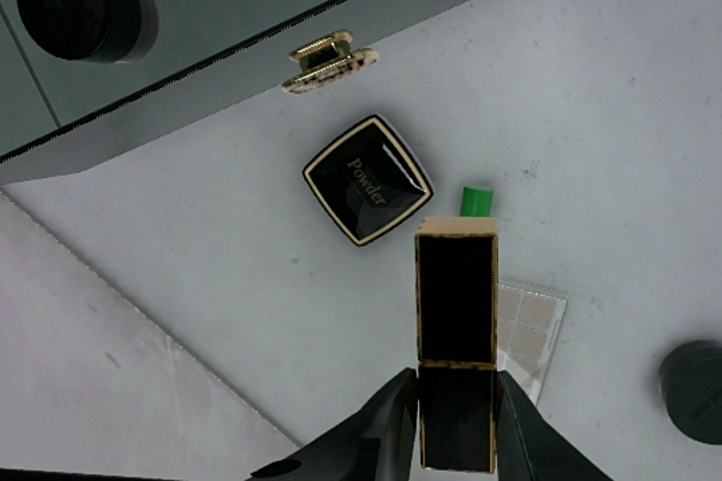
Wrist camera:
From the end effector fingertips to the black square compact it is 0.185 m.
Compared with the jaws, the small round jar located at (149,7) is off to the left.
The gripper's remaining advance to be level with the small round jar located at (149,7) is 0.142 m.
